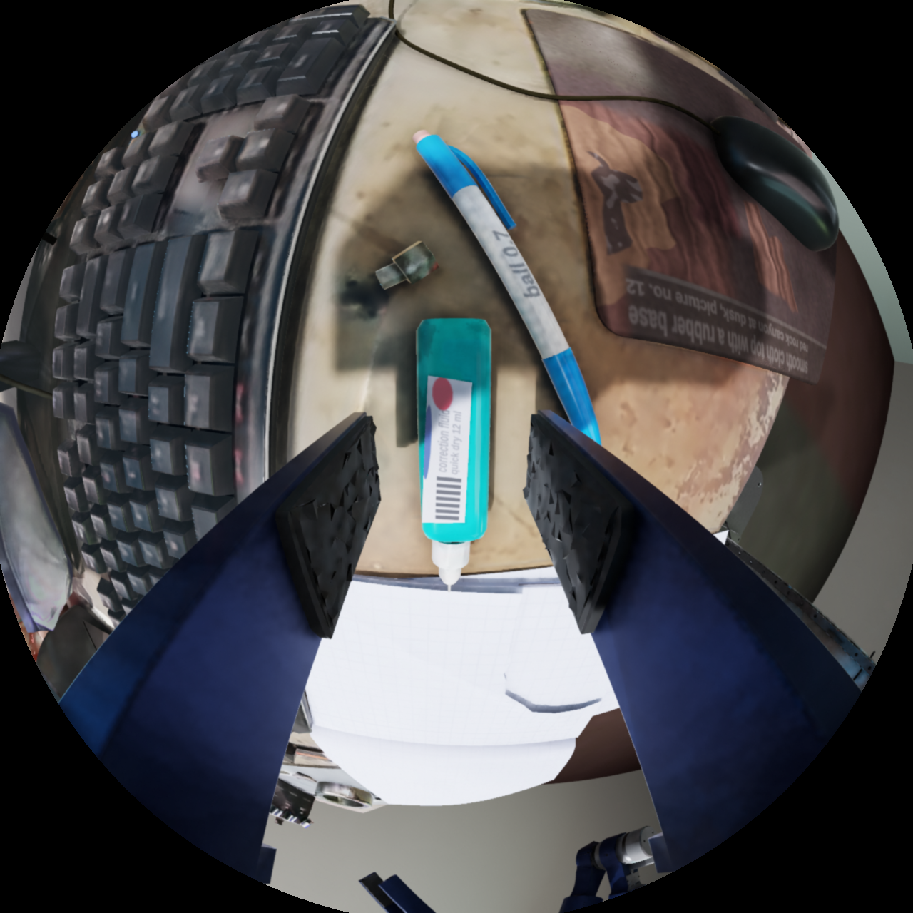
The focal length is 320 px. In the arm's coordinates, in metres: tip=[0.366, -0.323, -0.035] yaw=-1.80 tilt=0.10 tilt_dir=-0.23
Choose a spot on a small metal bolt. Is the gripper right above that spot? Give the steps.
Small metal bolt: at (421, 259)
Going straight down, the gripper lands at: (452, 448)
Offset right in the image ≈ -0.009 m
Offset up in the image ≈ 0.060 m
Image right, in the arm's axes = (cos(yaw), sin(yaw)) = (cos(-1.80), sin(-1.80)) = (-0.227, -0.974)
Image up, in the arm's axes = (-sin(yaw), cos(yaw)) = (0.974, -0.227)
Move = offset right × image right + offset up × image up = -0.009 × (-0.227, -0.974) + 0.060 × (0.974, -0.227) = (0.060, -0.005) m
Target = tip + move = (0.366, -0.323) + (0.060, -0.005) = (0.426, -0.328) m
Distance to move = √(0.060² + (-0.005)²) = 0.060 m
Lined up (within 0.02 m)? 0.060 ≥ 0.02, so no
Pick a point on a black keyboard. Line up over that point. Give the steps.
Black keyboard: at (217, 305)
Going straight down, the gripper lands at: (452, 448)
Offset right in the image ≈ -0.074 m
Offset up in the image ≈ 0.050 m
Image right, in the arm's axes = (cos(yaw), sin(yaw)) = (cos(-1.80), sin(-1.80)) = (-0.227, -0.974)
Image up, in the arm's axes = (-sin(yaw), cos(yaw)) = (0.974, -0.227)
Move = offset right × image right + offset up × image up = -0.074 × (-0.227, -0.974) + 0.050 × (0.974, -0.227) = (0.065, 0.061) m
Target = tip + move = (0.366, -0.323) + (0.065, 0.061) = (0.431, -0.262) m
Distance to move = √(0.065² + 0.061²) = 0.089 m
Lined up before the move (within 0.02 m)? 0.089 ≥ 0.02, so no
